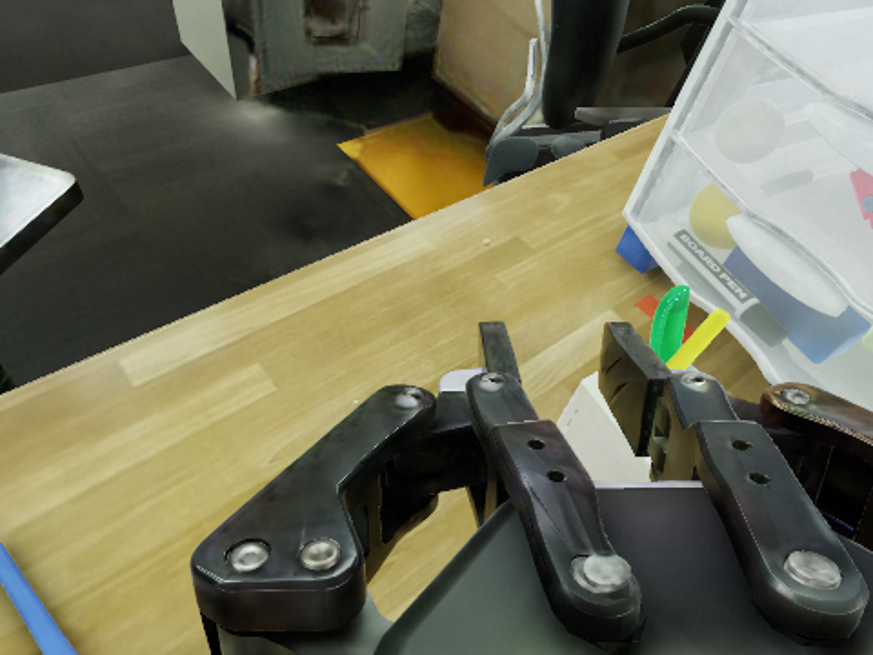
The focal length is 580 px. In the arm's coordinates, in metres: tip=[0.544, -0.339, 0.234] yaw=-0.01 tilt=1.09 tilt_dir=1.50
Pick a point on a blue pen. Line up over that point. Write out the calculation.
Blue pen: pixel (24, 599)
Where the gripper would land: (447, 570)
Error right in the image ≈ -0.218 m
Error up in the image ≈ -0.027 m
Image right, in the arm's axes = (cos(yaw), sin(yaw)) = (cos(-0.01), sin(-0.01)) = (1.000, -0.010)
Image up, in the arm's axes = (-sin(yaw), cos(yaw)) = (0.010, 1.000)
Move = error right × image right + error up × image up = -0.218 × (1.000, -0.010) + (-0.027) × (0.010, 1.000) = (-0.218, -0.025) m
New position = tip + move = (0.544, -0.339) + (-0.218, -0.025) = (0.326, -0.364) m
Distance to move = √((-0.218)² + (-0.025)²) = 0.219 m
Lined up to begin with (within 0.02 m)? 0.219 ≥ 0.02, so no
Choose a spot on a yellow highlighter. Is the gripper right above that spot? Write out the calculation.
Yellow highlighter: pixel (679, 357)
Where the gripper would land: (447, 570)
Error right in the image ≈ 0.111 m
Error up in the image ≈ 0.082 m
Image right, in the arm's axes = (cos(yaw), sin(yaw)) = (cos(-0.01), sin(-0.01)) = (1.000, -0.010)
Image up, in the arm's axes = (-sin(yaw), cos(yaw)) = (0.010, 1.000)
Move = error right × image right + error up × image up = 0.111 × (1.000, -0.010) + 0.082 × (0.010, 1.000) = (0.112, 0.081) m
New position = tip + move = (0.544, -0.339) + (0.112, 0.081) = (0.656, -0.258) m
Distance to move = √(0.112² + 0.081²) = 0.138 m
Lined up (within 0.02 m)? 0.138 ≥ 0.02, so no
